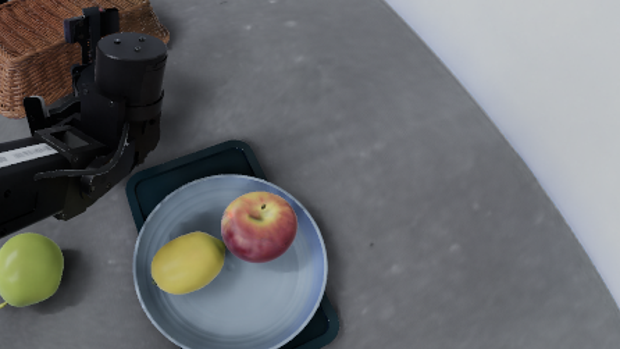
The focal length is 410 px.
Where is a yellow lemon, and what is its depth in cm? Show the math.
Pixel: (198, 266)
Edge pixels: (188, 233), (188, 293)
Span in pixels = 293 - 233 = 60 px
Real span ≈ 5.7 cm
Depth = focal length · real span / span in pixels = 410 · 5.7 / 60 = 39.0 cm
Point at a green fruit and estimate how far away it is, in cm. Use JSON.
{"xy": [31, 255], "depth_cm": 34.2}
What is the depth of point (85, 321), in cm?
37.6
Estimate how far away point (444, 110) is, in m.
0.578
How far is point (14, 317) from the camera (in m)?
0.364
